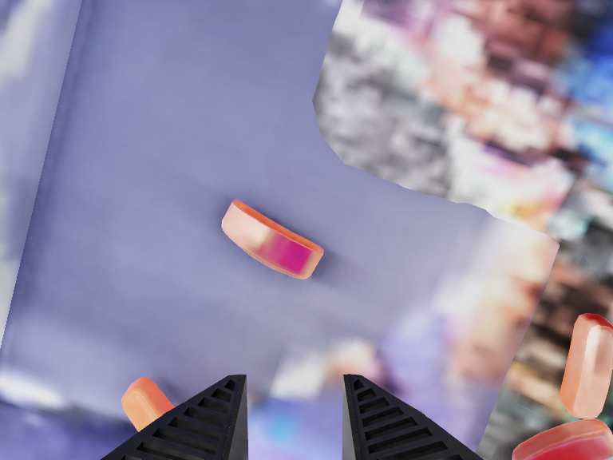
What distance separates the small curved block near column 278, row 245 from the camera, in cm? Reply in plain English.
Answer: The small curved block near column 278, row 245 appears at a camera distance of 20.1 centimeters.
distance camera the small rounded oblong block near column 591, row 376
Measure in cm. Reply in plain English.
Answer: The image puts the small rounded oblong block near column 591, row 376 at a depth of 20.3 centimeters.
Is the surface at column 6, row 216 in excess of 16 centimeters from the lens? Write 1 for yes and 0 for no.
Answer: 1
